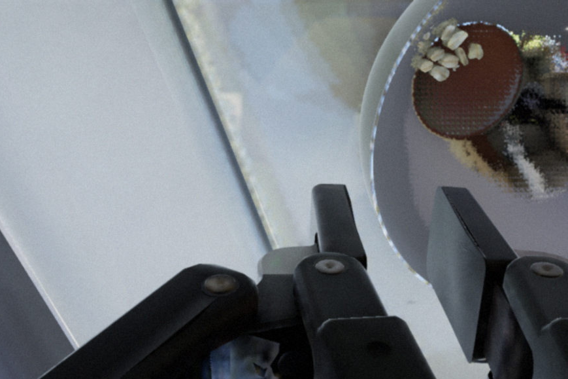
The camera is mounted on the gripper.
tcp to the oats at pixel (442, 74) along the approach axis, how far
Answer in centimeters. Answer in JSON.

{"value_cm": 12}

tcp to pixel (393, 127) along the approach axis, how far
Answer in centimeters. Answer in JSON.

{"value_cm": 11}

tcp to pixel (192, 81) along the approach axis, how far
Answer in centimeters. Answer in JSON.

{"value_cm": 11}

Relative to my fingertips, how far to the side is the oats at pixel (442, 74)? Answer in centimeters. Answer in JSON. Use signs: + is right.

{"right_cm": 4}

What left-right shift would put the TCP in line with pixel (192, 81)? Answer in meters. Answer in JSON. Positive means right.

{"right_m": -0.05}

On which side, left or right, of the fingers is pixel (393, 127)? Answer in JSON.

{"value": "right"}

